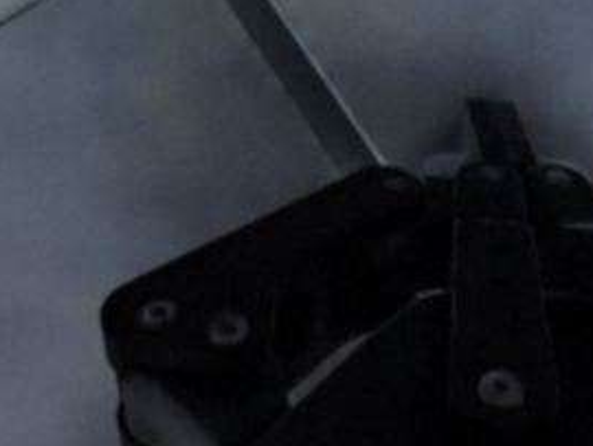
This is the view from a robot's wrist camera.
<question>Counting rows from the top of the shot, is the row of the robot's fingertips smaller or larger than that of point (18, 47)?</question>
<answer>larger</answer>
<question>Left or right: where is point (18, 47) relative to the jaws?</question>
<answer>left</answer>
